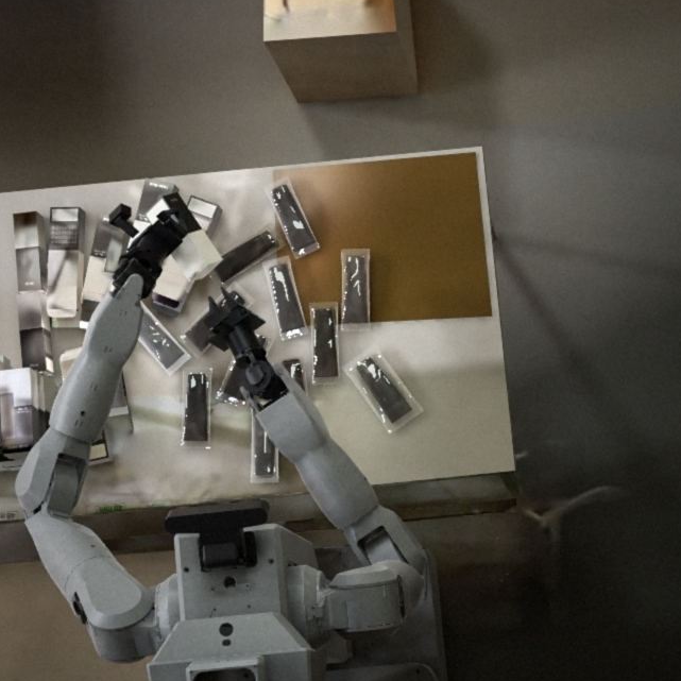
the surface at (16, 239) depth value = 4.59 meters
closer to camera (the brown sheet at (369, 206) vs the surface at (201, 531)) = the surface at (201, 531)
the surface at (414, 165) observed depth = 4.57 meters
